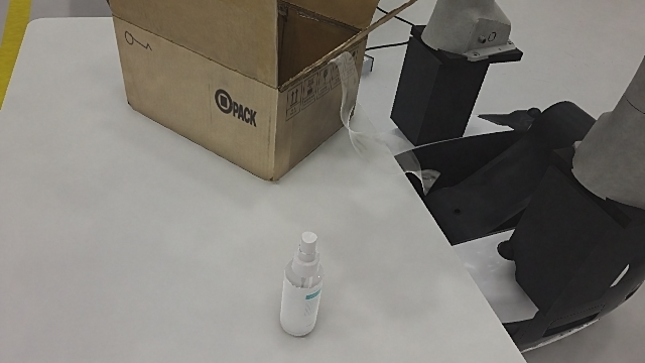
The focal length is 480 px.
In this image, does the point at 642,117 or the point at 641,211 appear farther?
the point at 641,211

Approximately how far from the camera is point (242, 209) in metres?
0.656

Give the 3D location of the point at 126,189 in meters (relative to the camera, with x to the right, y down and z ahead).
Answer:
(-0.269, 0.010, 0.660)

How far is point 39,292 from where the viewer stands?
1.724 feet

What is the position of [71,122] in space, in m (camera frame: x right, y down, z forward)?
(-0.396, -0.093, 0.757)

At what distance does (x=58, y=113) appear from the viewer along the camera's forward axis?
77.1 centimetres

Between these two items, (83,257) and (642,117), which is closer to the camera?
(83,257)

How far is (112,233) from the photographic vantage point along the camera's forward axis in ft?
1.965

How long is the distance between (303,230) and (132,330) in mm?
238

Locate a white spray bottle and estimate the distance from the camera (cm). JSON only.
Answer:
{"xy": [293, 294], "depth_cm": 47.5}

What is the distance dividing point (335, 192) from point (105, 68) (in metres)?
0.513

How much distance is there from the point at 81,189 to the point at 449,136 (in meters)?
0.885

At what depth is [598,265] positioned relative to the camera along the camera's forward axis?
2.674 feet

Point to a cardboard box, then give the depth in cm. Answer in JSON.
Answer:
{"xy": [188, 58], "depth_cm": 65.9}

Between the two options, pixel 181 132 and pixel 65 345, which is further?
pixel 181 132

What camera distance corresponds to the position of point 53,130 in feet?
2.419

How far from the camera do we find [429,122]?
1173mm

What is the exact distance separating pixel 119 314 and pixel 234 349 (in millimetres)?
131

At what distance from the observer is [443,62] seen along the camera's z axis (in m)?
1.064
